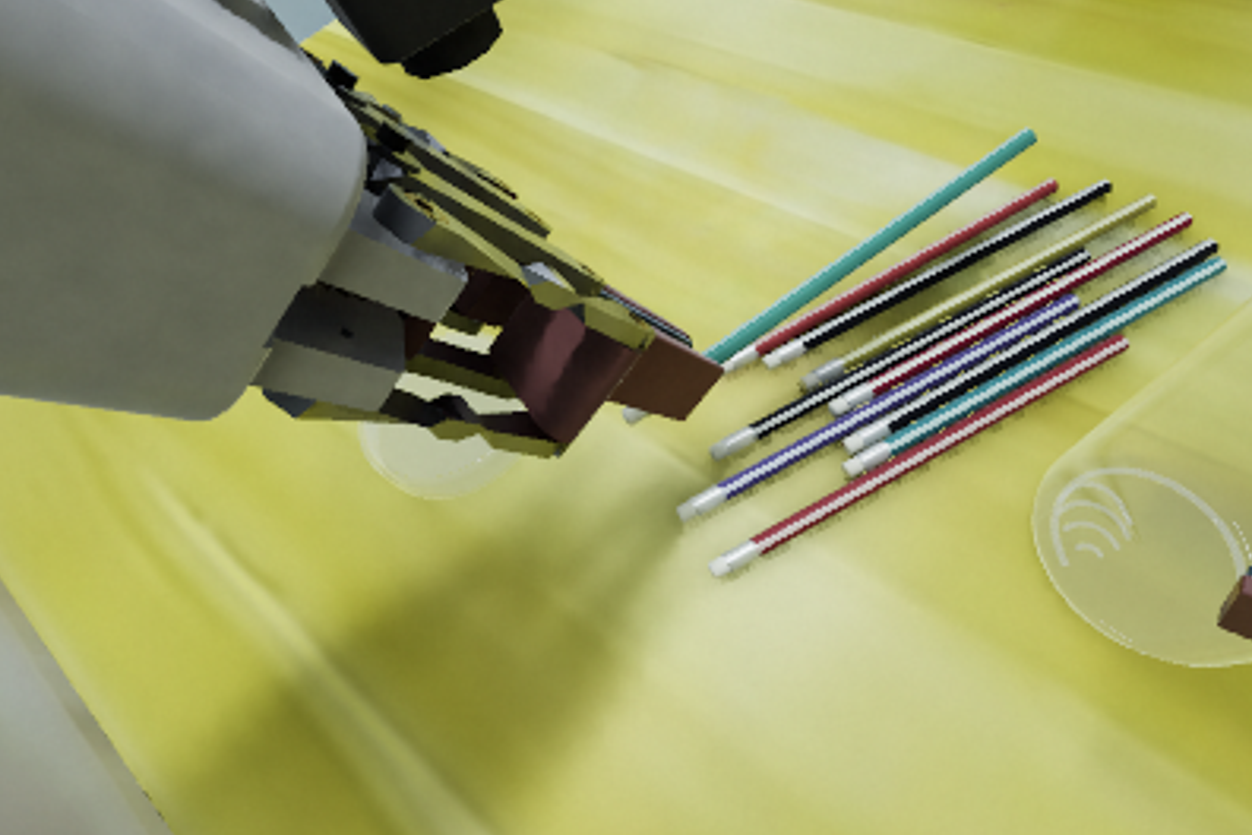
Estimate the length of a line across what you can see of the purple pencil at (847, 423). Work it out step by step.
Actual size ≈ 18.1 cm
Edge pixels: (679, 515), (1077, 298)
Size in pixels = √((1077 − 679)² + (515 − 298)²) = 453 px
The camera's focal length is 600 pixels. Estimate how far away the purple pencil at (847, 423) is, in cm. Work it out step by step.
Distance = focal length × actual size / size in pixels = 600 × 18.1 / 453 = 24.0 cm
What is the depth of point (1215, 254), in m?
0.253
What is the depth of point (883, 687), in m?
0.186
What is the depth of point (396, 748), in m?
0.192
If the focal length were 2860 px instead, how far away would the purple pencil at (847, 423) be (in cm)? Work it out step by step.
Distance = focal length × actual size / size in pixels = 2860 × 18.1 / 453 = 114.3 cm
